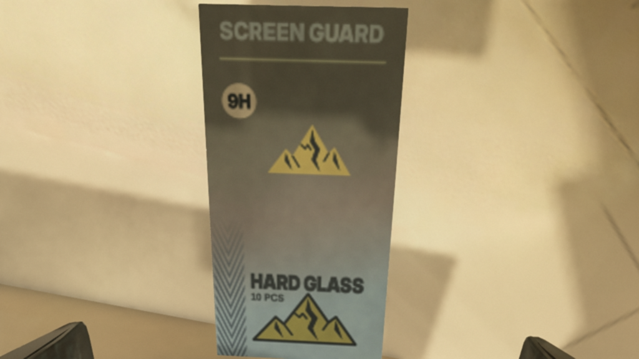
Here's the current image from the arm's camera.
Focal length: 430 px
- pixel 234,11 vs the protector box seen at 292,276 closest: pixel 234,11
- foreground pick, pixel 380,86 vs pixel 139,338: pixel 380,86
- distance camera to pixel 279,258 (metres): 0.220
